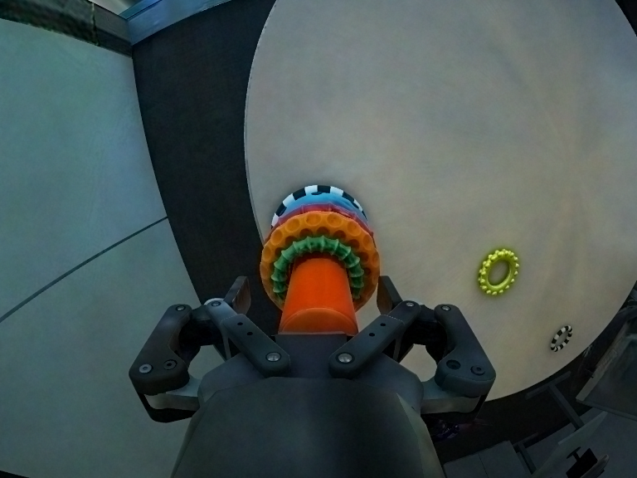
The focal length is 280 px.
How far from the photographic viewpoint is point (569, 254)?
321 millimetres

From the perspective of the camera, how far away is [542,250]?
0.319m

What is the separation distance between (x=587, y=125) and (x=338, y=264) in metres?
0.451

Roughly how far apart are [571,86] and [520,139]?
0.154m

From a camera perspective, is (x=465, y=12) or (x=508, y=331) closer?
(x=465, y=12)

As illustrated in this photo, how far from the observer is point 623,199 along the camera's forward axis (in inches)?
11.32

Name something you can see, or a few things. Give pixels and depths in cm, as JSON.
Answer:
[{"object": "green ring", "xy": [353, 267], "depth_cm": 18.3}, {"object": "yellow-green ring", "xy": [494, 288], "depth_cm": 32.6}]

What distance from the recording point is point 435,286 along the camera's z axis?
334mm

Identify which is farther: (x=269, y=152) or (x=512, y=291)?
(x=512, y=291)

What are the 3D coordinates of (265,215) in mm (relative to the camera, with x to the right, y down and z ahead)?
(-59, -27, 307)

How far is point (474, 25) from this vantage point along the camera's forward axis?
9.02 inches

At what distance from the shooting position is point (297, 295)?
13.9 centimetres

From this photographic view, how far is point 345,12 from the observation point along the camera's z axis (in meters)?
0.233

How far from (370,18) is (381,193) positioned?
0.204 m

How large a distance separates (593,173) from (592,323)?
1.119 feet

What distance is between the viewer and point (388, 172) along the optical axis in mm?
291

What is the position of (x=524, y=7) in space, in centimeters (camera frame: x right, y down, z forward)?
(28.6, -32.0, 20.9)

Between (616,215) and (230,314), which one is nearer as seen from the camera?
(230,314)
